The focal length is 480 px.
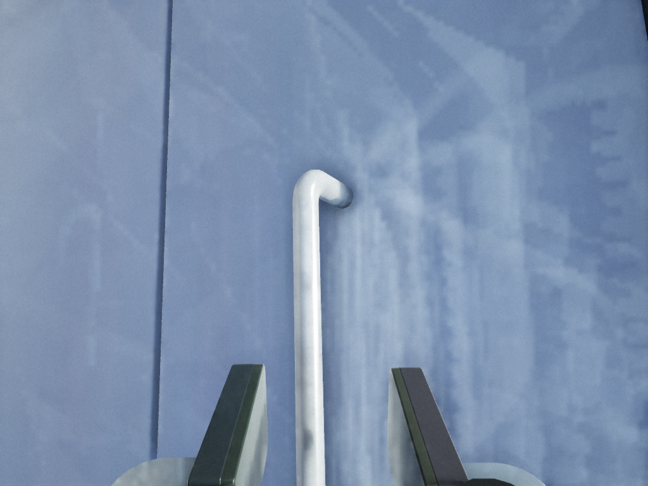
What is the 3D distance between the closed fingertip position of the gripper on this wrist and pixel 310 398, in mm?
16

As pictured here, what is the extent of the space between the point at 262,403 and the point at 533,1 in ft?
0.422

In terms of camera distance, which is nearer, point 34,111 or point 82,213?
point 82,213

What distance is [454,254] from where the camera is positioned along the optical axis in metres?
0.134

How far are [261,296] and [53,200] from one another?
135mm

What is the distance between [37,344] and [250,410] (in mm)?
185

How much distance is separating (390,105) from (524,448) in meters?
0.104

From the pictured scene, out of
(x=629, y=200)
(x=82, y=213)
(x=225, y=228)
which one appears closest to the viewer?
(x=629, y=200)

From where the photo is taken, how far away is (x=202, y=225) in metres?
0.181

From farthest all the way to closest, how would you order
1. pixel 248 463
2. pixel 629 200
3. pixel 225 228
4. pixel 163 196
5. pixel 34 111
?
1. pixel 34 111
2. pixel 163 196
3. pixel 225 228
4. pixel 629 200
5. pixel 248 463

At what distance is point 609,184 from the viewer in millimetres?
118

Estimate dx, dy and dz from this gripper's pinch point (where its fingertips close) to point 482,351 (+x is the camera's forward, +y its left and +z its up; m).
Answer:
(0.024, -0.041, 0.006)

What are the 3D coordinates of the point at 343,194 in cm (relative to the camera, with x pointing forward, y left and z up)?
(14.5, -0.6, 1.5)

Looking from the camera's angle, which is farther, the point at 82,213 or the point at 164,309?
the point at 82,213

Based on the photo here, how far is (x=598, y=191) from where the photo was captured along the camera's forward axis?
119 mm

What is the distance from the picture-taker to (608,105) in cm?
12.1

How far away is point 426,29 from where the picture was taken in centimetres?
14.8

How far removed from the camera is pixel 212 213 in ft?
0.589

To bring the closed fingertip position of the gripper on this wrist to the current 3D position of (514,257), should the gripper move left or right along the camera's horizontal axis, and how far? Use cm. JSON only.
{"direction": "right", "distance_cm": 4.9}

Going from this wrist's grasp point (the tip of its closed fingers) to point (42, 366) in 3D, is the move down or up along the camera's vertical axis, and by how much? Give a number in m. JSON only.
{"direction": "down", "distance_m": 0.021}

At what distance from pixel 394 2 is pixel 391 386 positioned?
12.3 centimetres

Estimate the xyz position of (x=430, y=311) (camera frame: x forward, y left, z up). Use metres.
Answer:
(0.135, -0.030, -0.019)

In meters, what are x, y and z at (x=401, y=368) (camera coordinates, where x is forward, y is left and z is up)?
(0.096, -0.016, -0.025)

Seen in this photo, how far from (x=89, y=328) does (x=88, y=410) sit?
3.4cm

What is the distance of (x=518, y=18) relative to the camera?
0.442 ft

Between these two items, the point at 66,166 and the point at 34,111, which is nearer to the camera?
the point at 66,166

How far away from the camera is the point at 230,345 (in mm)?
167
